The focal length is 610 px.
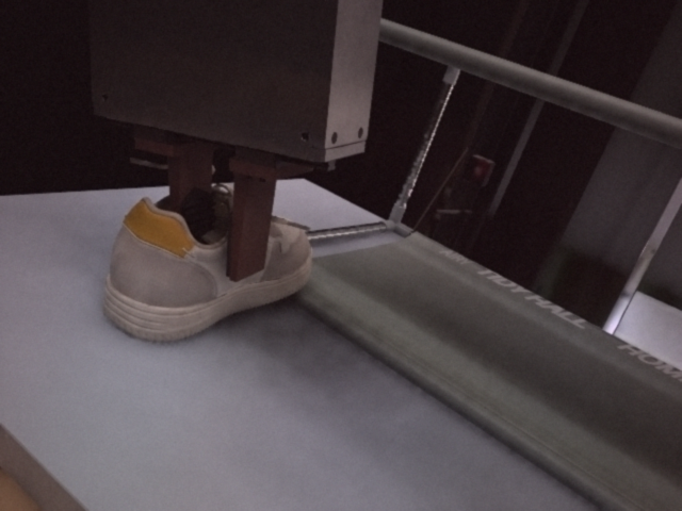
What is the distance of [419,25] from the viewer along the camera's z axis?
5.670 feet

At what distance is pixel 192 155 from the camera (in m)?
0.329

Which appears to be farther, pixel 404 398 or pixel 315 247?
pixel 315 247

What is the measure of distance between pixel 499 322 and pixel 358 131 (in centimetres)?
27.9

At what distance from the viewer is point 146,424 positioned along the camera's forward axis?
0.890ft

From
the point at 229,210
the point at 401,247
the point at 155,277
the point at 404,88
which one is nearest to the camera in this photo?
the point at 155,277

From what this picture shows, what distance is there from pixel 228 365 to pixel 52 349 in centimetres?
8.8

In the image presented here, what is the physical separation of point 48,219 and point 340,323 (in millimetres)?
214

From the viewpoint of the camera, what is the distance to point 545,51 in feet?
6.663

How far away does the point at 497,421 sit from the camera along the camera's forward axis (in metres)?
0.350

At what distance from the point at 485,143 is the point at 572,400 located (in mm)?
1613

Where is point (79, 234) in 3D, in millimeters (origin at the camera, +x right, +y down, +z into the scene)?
(-178, -14, 419)

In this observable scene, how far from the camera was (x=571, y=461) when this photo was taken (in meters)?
0.338

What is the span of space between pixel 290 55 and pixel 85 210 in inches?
10.32

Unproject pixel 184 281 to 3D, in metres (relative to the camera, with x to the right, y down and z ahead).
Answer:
(-0.082, 0.014, 0.321)

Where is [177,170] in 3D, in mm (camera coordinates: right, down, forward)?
(-86, -45, 324)

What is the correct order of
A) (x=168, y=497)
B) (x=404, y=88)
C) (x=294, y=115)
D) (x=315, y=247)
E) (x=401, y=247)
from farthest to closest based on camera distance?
(x=404, y=88) > (x=401, y=247) > (x=315, y=247) > (x=294, y=115) > (x=168, y=497)

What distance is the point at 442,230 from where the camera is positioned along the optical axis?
2.002 m

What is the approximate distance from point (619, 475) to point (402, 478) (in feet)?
0.477

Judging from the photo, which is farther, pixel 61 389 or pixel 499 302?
pixel 499 302

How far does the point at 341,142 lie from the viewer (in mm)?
282

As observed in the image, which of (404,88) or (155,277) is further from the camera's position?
(404,88)

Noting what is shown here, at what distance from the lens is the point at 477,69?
1.094ft
